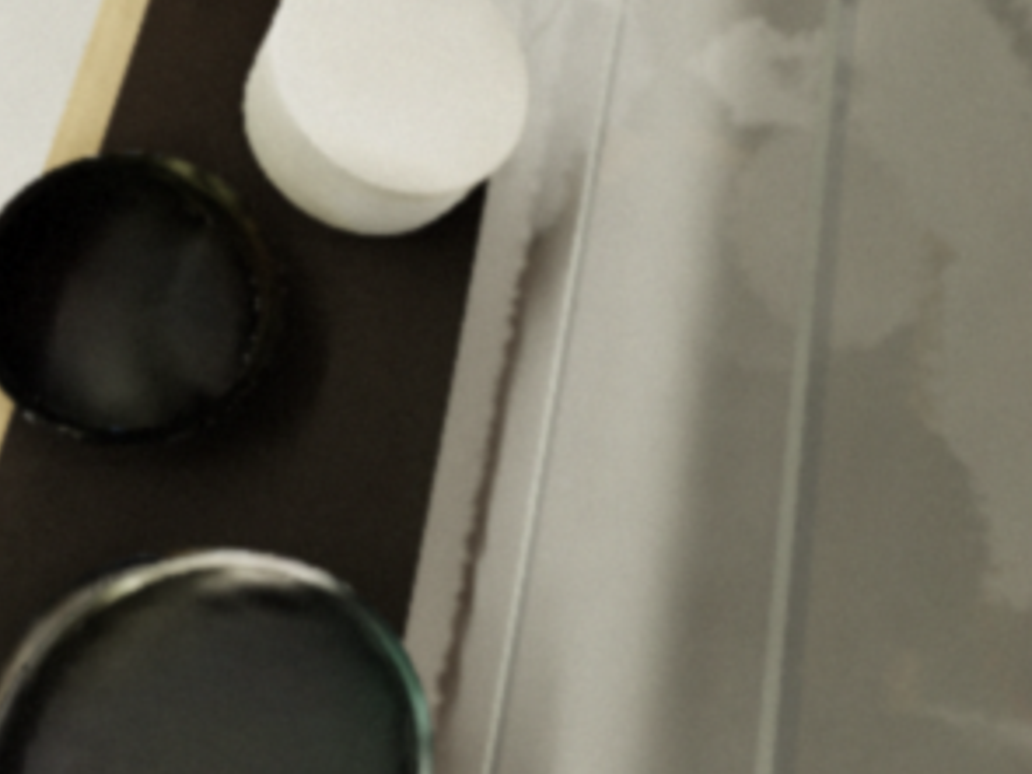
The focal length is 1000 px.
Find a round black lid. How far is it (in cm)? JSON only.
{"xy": [159, 292], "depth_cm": 24.4}
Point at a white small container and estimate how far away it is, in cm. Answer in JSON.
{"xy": [337, 85], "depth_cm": 23.6}
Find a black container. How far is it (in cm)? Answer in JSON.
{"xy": [222, 719], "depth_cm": 15.5}
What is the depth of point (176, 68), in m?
0.262
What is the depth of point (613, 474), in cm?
22.2
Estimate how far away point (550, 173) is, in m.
0.324
